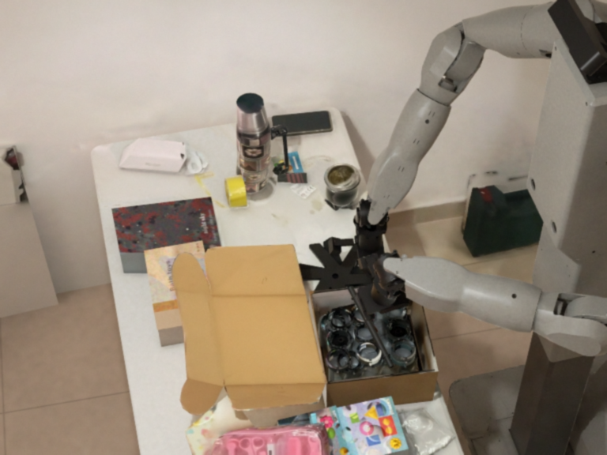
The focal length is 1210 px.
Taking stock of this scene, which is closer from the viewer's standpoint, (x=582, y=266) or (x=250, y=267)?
(x=582, y=266)

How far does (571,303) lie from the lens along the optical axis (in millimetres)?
2496

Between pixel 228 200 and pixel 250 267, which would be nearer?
pixel 250 267

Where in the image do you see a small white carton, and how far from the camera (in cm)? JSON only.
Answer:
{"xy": [145, 152], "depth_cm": 337.1}

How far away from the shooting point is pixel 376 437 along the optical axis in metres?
2.733

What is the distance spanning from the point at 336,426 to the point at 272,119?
1091 millimetres

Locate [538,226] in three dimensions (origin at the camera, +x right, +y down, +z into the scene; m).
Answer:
(0.779, -0.004, 4.007)

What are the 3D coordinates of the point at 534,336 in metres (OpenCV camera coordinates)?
(0.568, 0.269, 2.973)

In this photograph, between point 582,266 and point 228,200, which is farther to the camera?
point 228,200

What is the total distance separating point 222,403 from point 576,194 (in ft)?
3.073

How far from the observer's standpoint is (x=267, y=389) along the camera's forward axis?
108.28 inches

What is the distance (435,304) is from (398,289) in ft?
0.299

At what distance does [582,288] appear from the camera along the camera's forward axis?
2606 mm

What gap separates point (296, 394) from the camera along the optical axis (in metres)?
2.734

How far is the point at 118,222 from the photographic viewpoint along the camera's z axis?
316.9 centimetres

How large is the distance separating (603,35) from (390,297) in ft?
2.475

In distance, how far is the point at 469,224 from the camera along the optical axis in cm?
398.8

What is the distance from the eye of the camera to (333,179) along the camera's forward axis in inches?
127.86

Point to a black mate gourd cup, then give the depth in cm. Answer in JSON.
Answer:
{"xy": [344, 184], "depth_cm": 323.6}

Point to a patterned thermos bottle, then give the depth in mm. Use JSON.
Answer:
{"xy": [250, 150], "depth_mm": 3171}
